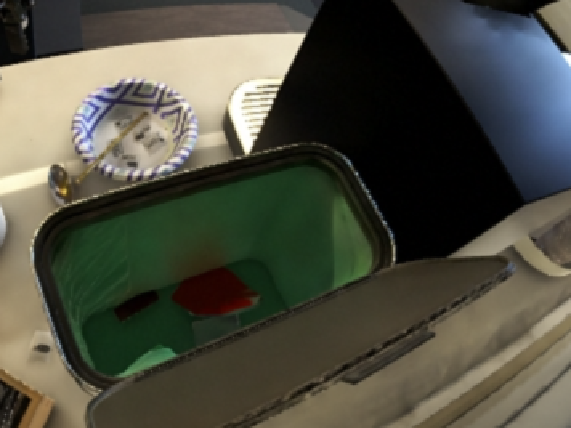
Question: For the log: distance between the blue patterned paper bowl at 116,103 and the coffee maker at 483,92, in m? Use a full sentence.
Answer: From the blue patterned paper bowl at 116,103 to the coffee maker at 483,92 it is 0.448 m.

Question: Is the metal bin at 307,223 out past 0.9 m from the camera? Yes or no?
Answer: no

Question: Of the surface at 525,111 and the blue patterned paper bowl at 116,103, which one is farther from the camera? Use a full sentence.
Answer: Of the blue patterned paper bowl at 116,103 and the surface at 525,111, the one with the larger depth is the blue patterned paper bowl at 116,103.

